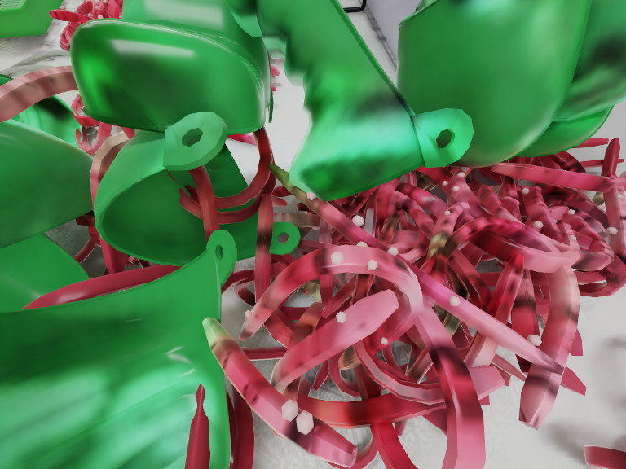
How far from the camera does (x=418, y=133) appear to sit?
79 millimetres

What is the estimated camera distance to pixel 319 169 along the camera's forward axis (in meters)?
0.092

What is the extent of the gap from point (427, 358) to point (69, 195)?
212 millimetres

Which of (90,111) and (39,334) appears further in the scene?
(39,334)

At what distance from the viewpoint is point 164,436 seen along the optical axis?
88mm

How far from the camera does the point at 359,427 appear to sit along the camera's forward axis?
10.1cm

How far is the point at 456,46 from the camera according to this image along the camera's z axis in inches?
3.96

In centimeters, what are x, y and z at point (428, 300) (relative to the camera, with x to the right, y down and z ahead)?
(4.6, 2.6, 9.2)

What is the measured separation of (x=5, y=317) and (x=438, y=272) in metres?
0.161

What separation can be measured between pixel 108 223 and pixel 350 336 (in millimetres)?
105

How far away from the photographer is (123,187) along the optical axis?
6.5 centimetres

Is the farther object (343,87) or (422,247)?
(422,247)

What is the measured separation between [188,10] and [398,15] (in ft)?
1.014

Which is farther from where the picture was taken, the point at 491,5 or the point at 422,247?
the point at 422,247

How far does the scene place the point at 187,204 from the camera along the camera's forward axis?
11.7 cm

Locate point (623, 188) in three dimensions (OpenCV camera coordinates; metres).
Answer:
(0.195, -0.029, 0.145)

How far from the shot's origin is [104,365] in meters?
0.085
